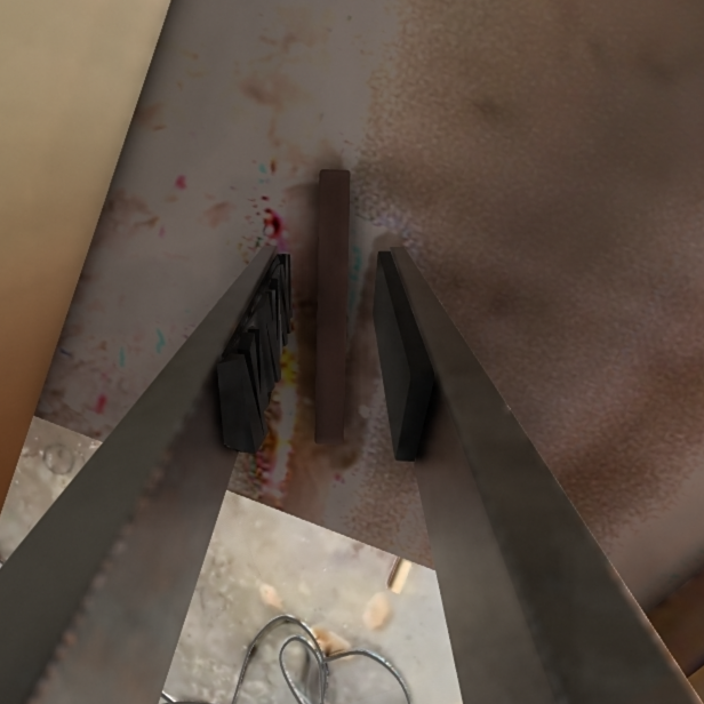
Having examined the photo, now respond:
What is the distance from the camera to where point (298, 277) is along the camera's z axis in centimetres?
10.0

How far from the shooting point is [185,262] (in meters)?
0.097

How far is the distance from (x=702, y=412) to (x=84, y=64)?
20.7 cm

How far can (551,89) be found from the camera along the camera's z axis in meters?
0.095

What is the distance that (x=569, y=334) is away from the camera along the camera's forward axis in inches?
4.26

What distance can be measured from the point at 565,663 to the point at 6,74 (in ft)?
0.389

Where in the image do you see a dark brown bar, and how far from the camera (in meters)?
[338,192], 0.087 meters

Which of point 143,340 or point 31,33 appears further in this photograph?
point 143,340

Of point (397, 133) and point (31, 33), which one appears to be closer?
point (31, 33)

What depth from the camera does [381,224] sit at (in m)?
0.099

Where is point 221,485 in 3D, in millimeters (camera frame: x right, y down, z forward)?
(-19, 19, 45)

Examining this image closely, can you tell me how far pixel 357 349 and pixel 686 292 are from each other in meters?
0.104

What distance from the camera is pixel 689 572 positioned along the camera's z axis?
0.125 metres

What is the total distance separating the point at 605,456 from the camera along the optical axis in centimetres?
11.6

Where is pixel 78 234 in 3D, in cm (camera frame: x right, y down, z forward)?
(-8.6, -3.7, 8.8)

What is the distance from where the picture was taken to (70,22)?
0.061 meters

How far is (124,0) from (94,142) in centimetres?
3.6

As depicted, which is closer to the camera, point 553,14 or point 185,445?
point 185,445
